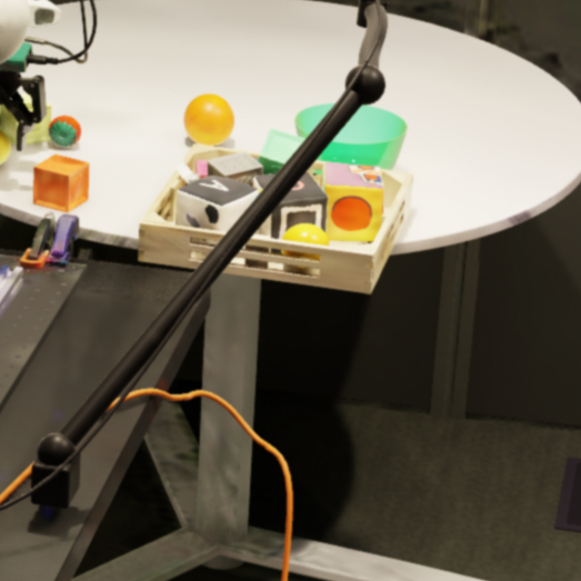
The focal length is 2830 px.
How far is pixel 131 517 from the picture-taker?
14.669 feet

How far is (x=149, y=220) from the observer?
11.632ft

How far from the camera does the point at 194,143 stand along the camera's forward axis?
3933mm

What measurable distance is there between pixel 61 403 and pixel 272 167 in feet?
2.098

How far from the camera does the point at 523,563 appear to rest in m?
4.416

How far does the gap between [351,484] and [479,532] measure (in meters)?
0.241

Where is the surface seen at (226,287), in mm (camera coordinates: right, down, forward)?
(-94, -5, 4146)

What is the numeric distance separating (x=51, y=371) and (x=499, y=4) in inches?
61.88

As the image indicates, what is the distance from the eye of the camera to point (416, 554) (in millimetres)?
4420

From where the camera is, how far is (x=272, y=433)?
4764mm

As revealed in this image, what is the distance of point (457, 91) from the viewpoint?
13.713 feet

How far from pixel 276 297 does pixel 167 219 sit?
116.7 cm

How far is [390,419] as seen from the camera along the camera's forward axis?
4841 mm

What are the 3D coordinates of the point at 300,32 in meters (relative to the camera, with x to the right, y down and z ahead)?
(0.015, -0.398, 4.377)
